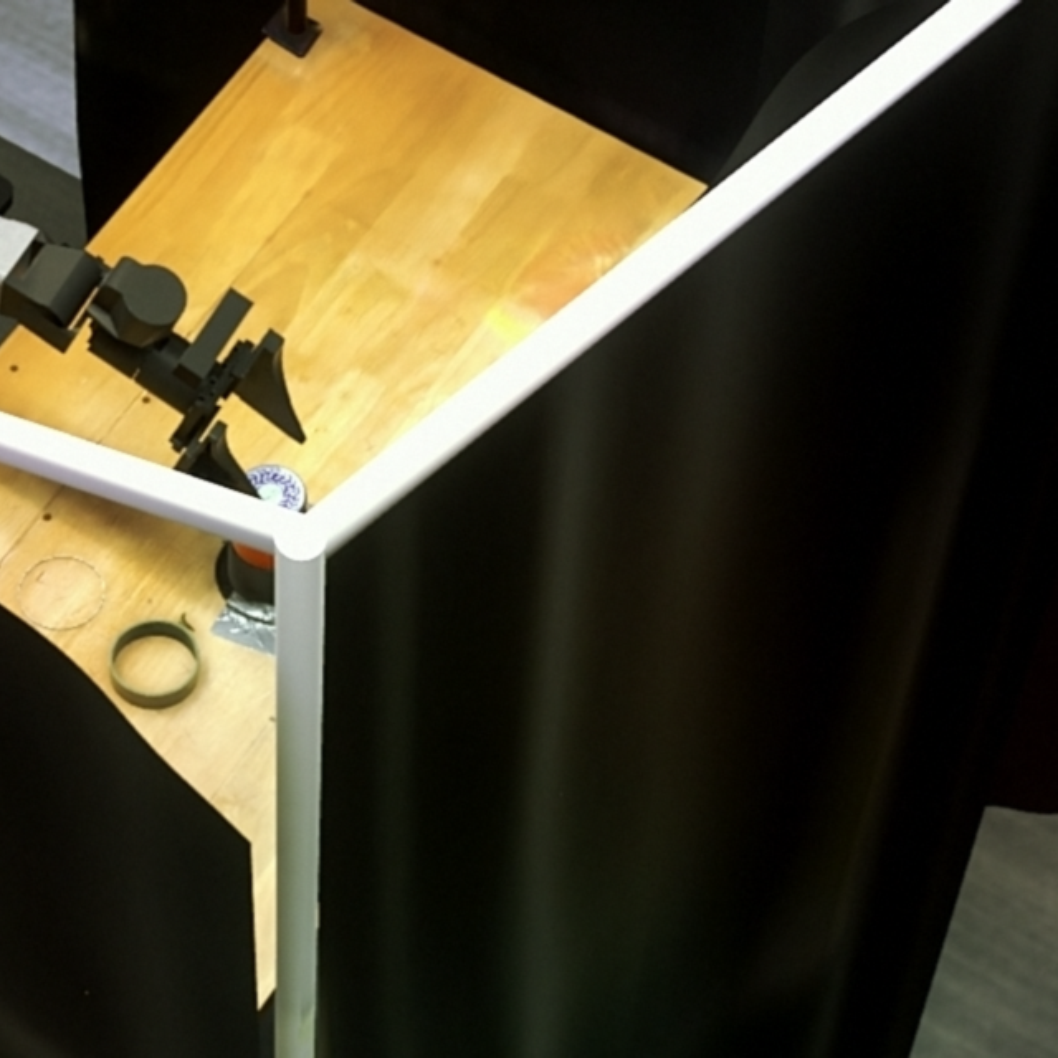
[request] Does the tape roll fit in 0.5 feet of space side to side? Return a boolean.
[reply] true
